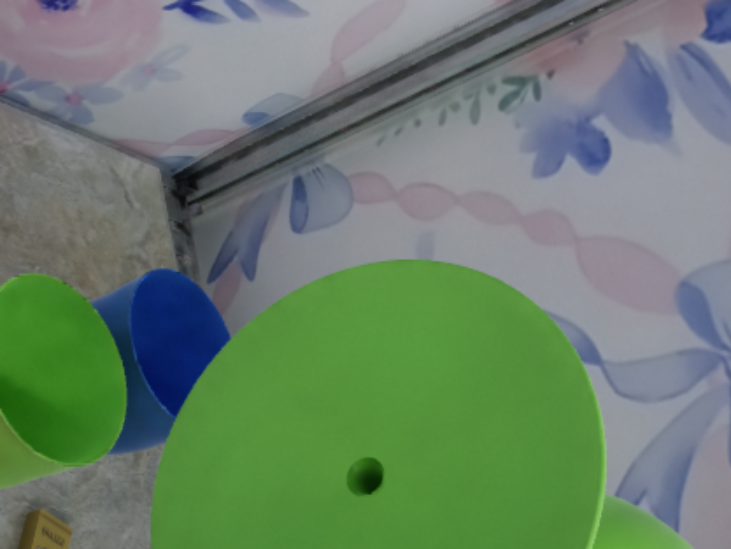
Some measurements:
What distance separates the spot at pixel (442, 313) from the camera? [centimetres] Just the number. 18.0
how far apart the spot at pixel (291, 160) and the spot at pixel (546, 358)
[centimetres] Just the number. 75.6
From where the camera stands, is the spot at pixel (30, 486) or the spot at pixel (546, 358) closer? spot at pixel (546, 358)
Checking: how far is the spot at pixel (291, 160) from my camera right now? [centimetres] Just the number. 91.1
